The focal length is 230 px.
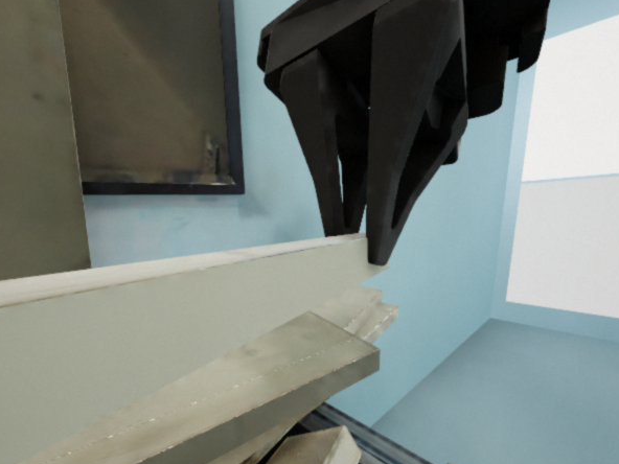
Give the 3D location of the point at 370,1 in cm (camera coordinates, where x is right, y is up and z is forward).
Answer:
(1.8, 7.1, 8.6)

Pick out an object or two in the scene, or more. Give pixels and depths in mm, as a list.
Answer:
- long board [377,325]: 292 mm

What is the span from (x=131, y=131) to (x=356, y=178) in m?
0.467

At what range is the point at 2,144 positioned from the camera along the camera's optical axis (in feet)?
0.843

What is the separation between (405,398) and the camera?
1172 millimetres

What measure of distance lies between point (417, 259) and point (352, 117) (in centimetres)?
121.5

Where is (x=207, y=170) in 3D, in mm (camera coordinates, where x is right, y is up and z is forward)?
(-221, 120, 499)

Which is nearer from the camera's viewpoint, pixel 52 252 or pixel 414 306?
pixel 52 252

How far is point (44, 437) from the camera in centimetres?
2.0

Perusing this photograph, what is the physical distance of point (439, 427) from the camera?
3.291ft

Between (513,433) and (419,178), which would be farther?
(513,433)

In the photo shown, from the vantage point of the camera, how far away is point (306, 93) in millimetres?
96

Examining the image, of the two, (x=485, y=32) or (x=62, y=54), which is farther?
(x=62, y=54)

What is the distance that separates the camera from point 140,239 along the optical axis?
0.425 metres

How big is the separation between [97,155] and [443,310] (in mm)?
1729

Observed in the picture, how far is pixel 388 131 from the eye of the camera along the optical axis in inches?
3.20

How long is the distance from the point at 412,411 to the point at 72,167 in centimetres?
150.7

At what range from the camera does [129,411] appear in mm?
92
